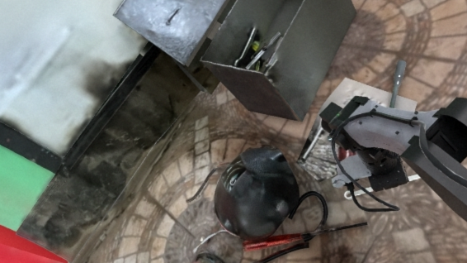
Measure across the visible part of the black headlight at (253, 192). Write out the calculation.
Physical span ≈ 25.9 cm
Edges: (246, 149), (262, 240)
Span in pixels = sqrt((262 - 246)^2 + (240 - 149)^2) = 92 px
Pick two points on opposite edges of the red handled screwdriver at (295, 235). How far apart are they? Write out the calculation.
Physical span ≈ 30.8 cm
Edges: (242, 247), (367, 221)
Span in pixels = sqrt((367 - 242)^2 + (247 - 221)^2) = 128 px
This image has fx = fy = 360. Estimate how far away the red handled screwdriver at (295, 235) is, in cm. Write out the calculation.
Depth = focal length * physical span / span in pixels = 360 * 30.8 / 128 = 86.6 cm
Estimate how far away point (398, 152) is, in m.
0.481
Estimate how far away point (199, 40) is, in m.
1.034
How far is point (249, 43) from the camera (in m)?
1.153
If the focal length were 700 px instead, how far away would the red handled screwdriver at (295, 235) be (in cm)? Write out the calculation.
Depth = focal length * physical span / span in pixels = 700 * 30.8 / 128 = 168.4 cm
